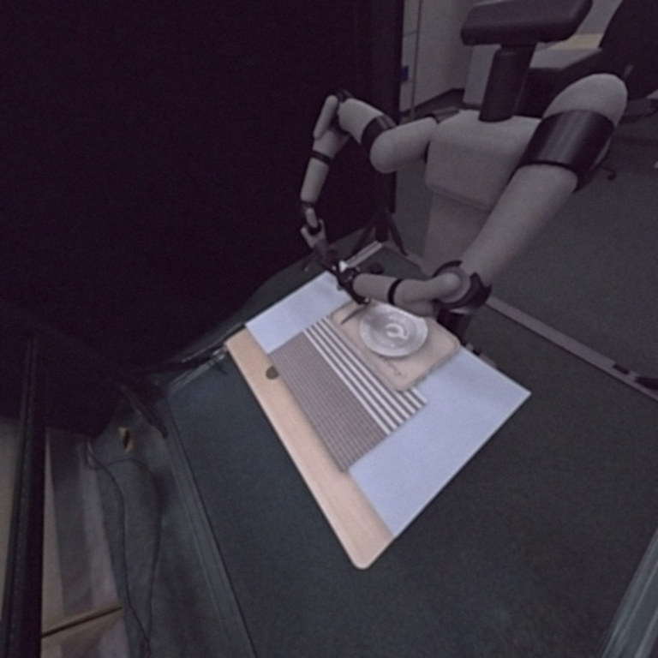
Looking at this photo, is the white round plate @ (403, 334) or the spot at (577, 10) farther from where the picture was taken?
I think the white round plate @ (403, 334).
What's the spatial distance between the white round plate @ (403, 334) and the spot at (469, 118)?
It comes to 540mm.
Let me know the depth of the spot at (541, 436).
It's about 1141mm away.
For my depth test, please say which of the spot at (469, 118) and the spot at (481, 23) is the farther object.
It would be the spot at (469, 118).
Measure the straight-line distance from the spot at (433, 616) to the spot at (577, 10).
approx 1538mm
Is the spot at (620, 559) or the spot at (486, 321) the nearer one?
That's the spot at (620, 559).
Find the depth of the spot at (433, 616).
Around 878mm.
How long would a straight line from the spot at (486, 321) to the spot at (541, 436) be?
About 674mm.
